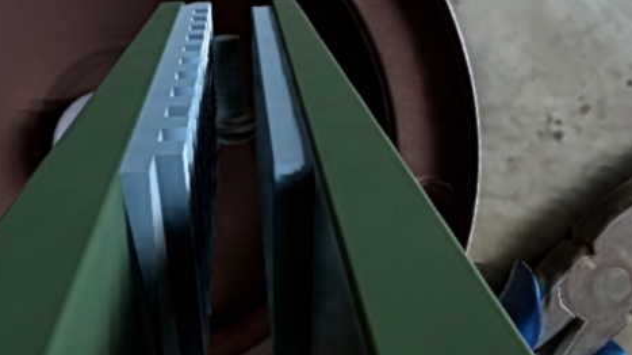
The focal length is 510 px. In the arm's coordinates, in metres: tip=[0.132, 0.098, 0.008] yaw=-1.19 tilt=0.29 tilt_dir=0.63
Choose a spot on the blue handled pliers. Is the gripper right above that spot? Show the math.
Blue handled pliers: pixel (628, 231)
Spot straight below the gripper: (253, 52)
Error right in the image ≈ 0.112 m
Error up in the image ≈ -0.058 m
Image right, in the arm's axes = (cos(yaw), sin(yaw)) = (cos(-1.19), sin(-1.19)) = (0.372, -0.928)
Image up, in the arm's axes = (-sin(yaw), cos(yaw)) = (0.928, 0.372)
Move = error right × image right + error up × image up = 0.112 × (0.372, -0.928) + (-0.058) × (0.928, 0.372) = (-0.012, -0.126) m
New position = tip + move = (0.132, 0.098) + (-0.012, -0.126) = (0.120, -0.028) m
Length of the move = √((-0.012)² + (-0.126)²) = 0.127 m
Lined up (within 0.02 m)? 0.127 ≥ 0.02, so no
